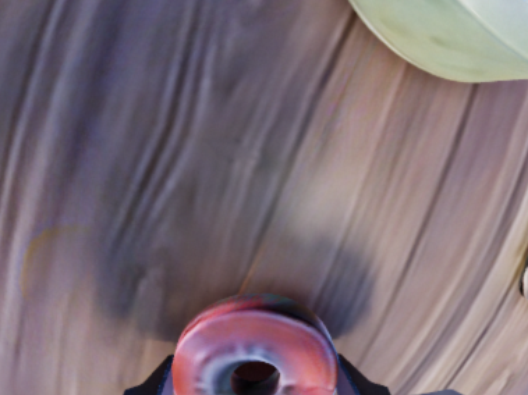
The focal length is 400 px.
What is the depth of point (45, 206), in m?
0.157
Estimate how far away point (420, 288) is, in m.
0.168
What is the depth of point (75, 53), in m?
0.142
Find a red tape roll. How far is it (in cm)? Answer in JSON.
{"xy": [224, 347], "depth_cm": 14.5}
